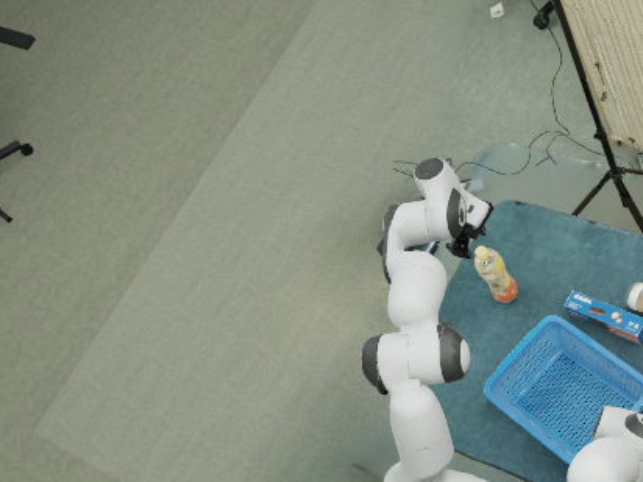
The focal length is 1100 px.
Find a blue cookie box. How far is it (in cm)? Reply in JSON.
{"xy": [628, 322], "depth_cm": 269.9}
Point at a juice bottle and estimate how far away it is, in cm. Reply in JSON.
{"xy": [501, 286], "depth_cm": 284.1}
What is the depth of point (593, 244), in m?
2.896
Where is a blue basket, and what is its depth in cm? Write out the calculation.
Pixel: (559, 448)
Endpoints: (532, 435), (603, 346)
Span in pixels = √((603 - 532)² + (435 - 346)²) = 114 px
True span ≈ 27.5 cm
Distance from the camera = focal length · true span / span in pixels = 1100 · 27.5 / 114 = 265.4 cm
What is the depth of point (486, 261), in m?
2.750
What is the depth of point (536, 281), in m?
2.906
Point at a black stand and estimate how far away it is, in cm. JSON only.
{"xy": [614, 173], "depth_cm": 337.4}
